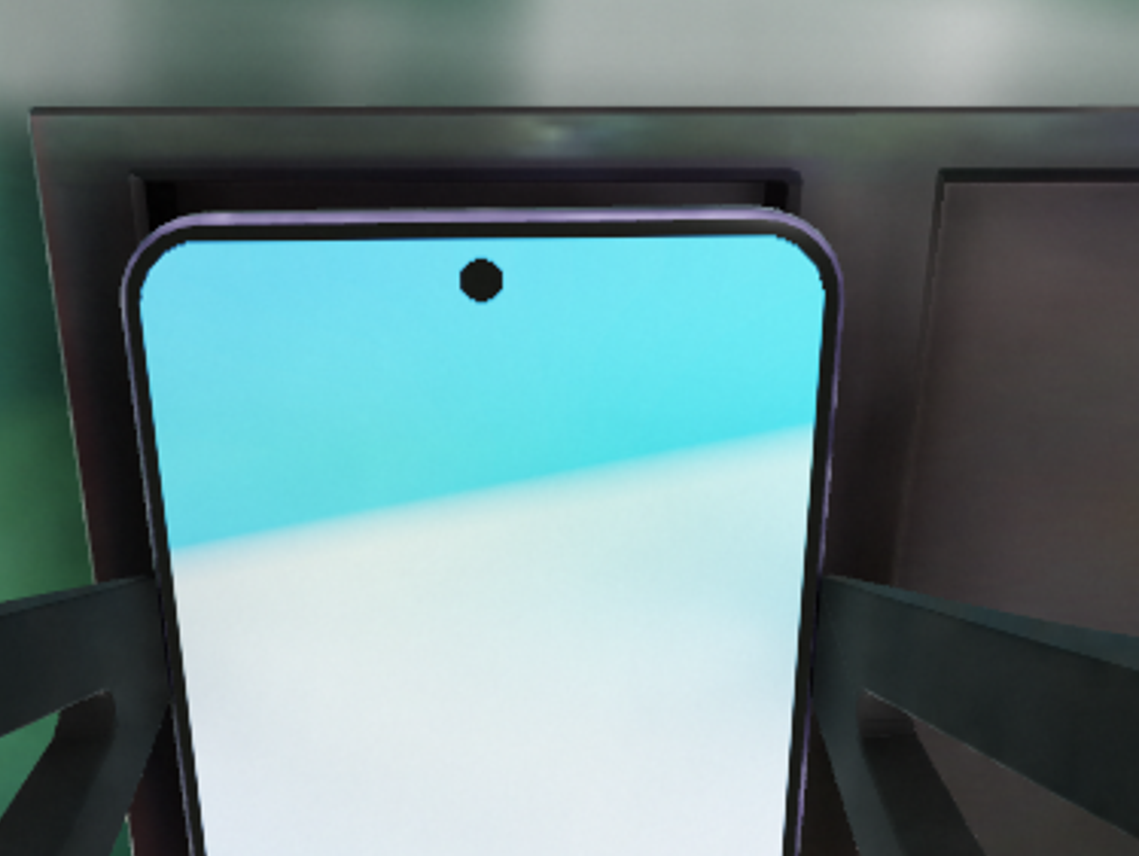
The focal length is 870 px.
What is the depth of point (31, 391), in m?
0.134
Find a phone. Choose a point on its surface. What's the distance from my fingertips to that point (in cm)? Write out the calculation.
Where the fingertips would meet: at (491, 628), depth ≈ 10.2 cm
Phone: at (513, 677), depth ≈ 10.0 cm
Forward = object depth - fingertip depth = 10.0 - 10.2 = -0.2 cm
Right of the fingertips ≈ 0.3 cm
Down from the fingertips ≈ 0.5 cm
Distance = √(forward² + right² + down²) = √((-0.2)² + 0.3² + 0.5²) = 0.6 cm
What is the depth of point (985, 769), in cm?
13.8
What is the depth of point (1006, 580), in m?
0.129
